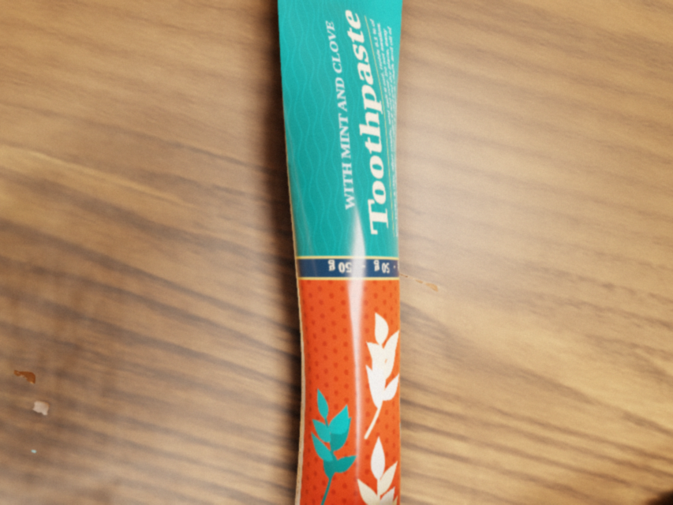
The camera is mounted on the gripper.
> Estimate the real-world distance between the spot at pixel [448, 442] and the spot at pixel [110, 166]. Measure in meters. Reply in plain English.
From the spot at pixel [448, 442] to the spot at pixel [110, 166] it is 0.095 metres.
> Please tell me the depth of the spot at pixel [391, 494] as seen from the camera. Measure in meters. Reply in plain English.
The spot at pixel [391, 494] appears at a camera distance of 0.110 metres.
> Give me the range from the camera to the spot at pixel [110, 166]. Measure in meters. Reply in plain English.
The spot at pixel [110, 166] is at a depth of 0.117 metres.
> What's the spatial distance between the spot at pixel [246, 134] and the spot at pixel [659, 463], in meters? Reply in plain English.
Going straight from the spot at pixel [246, 134] to the spot at pixel [659, 463] covers 0.130 metres.
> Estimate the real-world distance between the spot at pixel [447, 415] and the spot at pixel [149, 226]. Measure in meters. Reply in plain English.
From the spot at pixel [447, 415] to the spot at pixel [149, 226] it is 0.078 metres.
